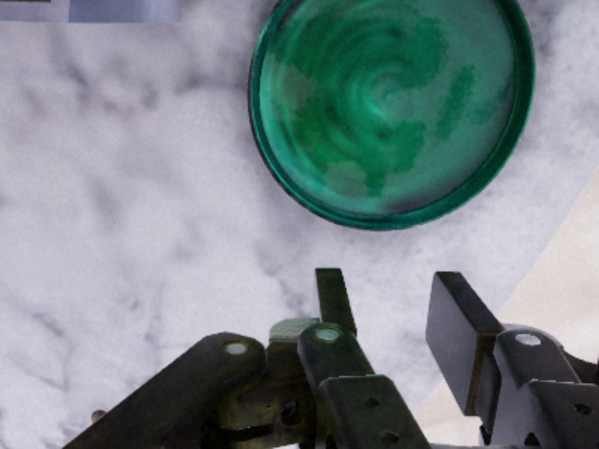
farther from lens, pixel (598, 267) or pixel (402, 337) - Pixel (598, 267).
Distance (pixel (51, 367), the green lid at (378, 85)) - 16.1 centimetres.
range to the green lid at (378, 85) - 20.5 centimetres.
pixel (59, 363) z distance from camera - 23.5 centimetres.
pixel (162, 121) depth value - 20.9 centimetres.
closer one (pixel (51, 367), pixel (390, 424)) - Pixel (390, 424).
